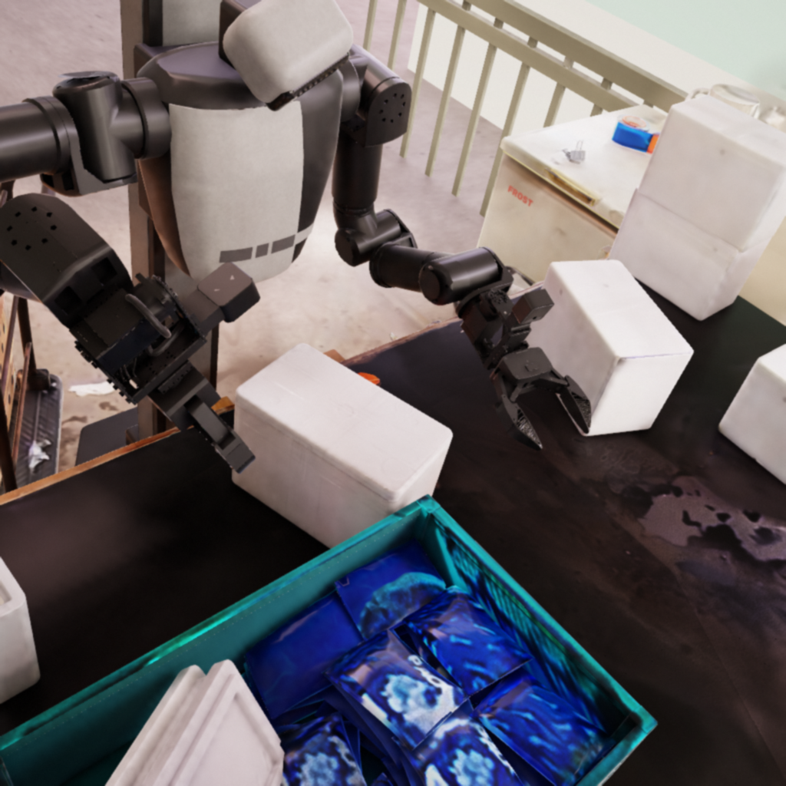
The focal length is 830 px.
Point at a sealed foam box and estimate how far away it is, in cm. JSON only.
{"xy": [710, 188], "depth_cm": 173.4}
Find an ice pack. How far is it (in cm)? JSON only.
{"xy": [280, 665], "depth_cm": 99.6}
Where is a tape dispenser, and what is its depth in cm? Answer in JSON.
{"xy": [634, 133], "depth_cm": 247.7}
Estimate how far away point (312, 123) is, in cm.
119.2
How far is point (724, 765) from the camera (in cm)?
109.8
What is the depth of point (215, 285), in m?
0.840
